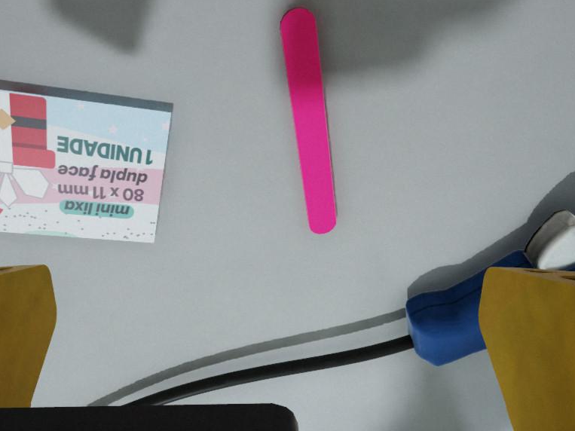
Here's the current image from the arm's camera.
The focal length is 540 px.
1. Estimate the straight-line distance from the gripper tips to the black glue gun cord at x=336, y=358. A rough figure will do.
About 0.12 m straight-line.
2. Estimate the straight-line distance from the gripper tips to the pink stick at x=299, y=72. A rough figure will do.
About 0.07 m straight-line.
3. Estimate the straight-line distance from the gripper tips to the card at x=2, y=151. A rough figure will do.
About 0.09 m straight-line.
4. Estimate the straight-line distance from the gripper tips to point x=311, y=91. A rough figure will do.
About 0.07 m straight-line.
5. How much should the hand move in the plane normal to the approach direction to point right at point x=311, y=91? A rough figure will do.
You'd move 0.01 m to the right and 0.04 m up.
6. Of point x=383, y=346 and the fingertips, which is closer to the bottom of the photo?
Point x=383, y=346 is nearer the bottom of the photo than the fingertips.
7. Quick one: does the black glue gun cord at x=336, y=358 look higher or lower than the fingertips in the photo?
The black glue gun cord at x=336, y=358 is lower in the photo.
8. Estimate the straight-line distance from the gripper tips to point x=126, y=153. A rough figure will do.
About 0.07 m straight-line.
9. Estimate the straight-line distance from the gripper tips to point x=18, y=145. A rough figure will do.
About 0.09 m straight-line.
